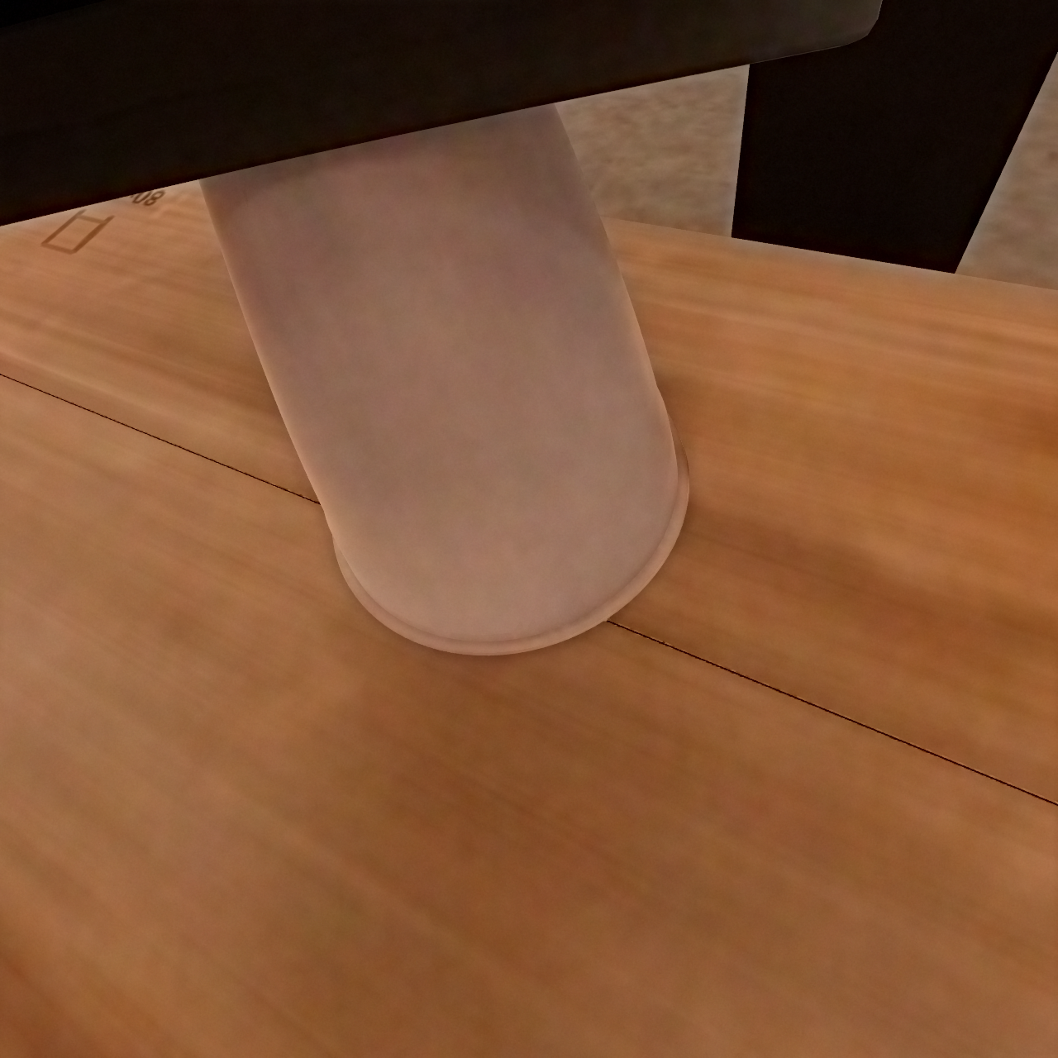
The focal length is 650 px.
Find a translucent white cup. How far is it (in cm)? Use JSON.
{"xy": [467, 372], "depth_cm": 10.7}
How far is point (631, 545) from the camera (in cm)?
15.8
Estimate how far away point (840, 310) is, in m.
0.20
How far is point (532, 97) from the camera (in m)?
0.07
